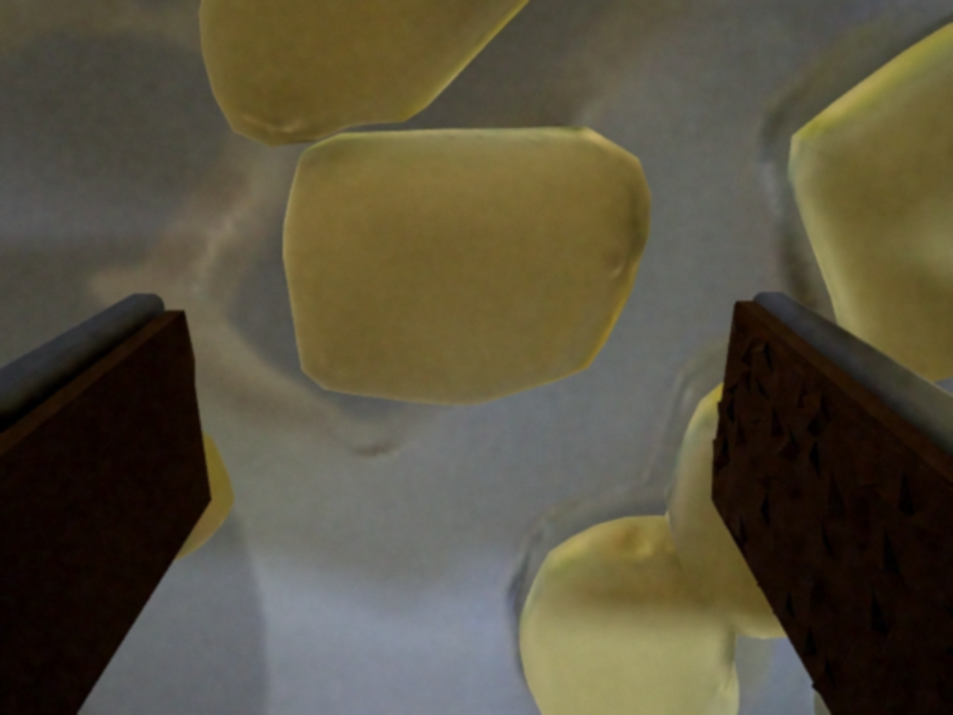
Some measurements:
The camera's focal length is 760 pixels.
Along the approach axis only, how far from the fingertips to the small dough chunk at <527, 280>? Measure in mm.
Ignoring sideways offset, the small dough chunk at <527, 280> is ahead of the fingertips along the gripper's axis by 7 mm.
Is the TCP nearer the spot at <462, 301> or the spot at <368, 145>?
Checking the spot at <462, 301> against the spot at <368, 145>, the one nearer my gripper is the spot at <462, 301>.
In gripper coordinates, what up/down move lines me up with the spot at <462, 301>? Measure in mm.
The gripper's vertical error to the spot at <462, 301>, expressed in its own frame, is 10 mm up.
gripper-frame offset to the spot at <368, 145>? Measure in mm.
The fingertips will meet the spot at <368, 145> after a gripper-frame move of 11 mm to the left, 28 mm up and 13 mm forward.
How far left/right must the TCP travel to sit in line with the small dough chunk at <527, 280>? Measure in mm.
The left/right gap between the gripper fingers and the small dough chunk at <527, 280> measures 8 mm to the right.
